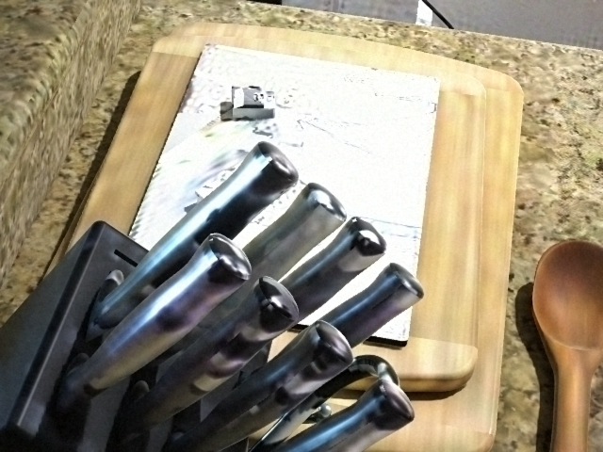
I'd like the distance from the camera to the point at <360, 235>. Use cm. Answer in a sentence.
Looking through the camera, the point at <360, 235> is about 46.1 centimeters away.

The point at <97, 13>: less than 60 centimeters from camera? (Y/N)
N

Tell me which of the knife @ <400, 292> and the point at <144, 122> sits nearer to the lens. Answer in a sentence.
Of the two, the knife @ <400, 292> and the point at <144, 122>, the one nearest the camera is the knife @ <400, 292>.

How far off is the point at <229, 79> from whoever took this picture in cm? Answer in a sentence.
Measured from the camera, the point at <229, 79> is 94.8 centimeters away.

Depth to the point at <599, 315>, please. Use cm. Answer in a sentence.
The point at <599, 315> appears at a camera distance of 81.8 centimeters.

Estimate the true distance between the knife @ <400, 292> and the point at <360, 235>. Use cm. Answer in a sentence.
Taking depth into account, the knife @ <400, 292> and the point at <360, 235> are 3.3 centimeters apart.

